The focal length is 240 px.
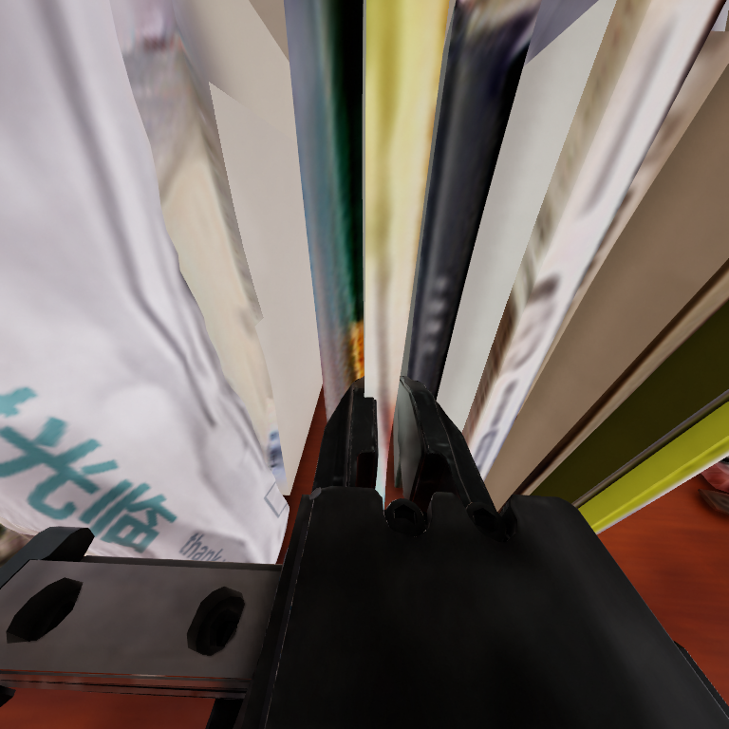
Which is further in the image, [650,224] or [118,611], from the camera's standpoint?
[650,224]

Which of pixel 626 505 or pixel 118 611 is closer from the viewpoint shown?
pixel 118 611

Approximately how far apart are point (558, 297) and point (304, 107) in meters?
0.09

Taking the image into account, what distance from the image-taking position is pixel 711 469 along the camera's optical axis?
8.25 inches

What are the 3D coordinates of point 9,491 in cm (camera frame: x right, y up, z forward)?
(-8.4, -3.0, 5.7)

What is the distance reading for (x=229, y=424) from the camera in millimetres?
116

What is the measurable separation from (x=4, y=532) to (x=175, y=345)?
193mm

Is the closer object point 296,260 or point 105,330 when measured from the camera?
point 105,330

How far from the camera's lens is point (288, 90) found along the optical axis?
128 millimetres

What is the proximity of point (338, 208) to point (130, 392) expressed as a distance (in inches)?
3.30

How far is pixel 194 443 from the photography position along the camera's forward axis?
0.09m

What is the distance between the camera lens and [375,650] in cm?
2.0

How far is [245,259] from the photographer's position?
0.10 metres

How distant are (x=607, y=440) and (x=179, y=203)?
0.20 metres

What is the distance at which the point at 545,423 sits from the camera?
5.08 inches

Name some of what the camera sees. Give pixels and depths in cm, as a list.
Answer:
- upright book [401,71]: 3.5 cm

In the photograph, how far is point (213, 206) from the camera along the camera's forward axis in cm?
8.1

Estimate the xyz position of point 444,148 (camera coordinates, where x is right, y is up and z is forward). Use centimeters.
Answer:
(2.6, 7.0, 7.8)
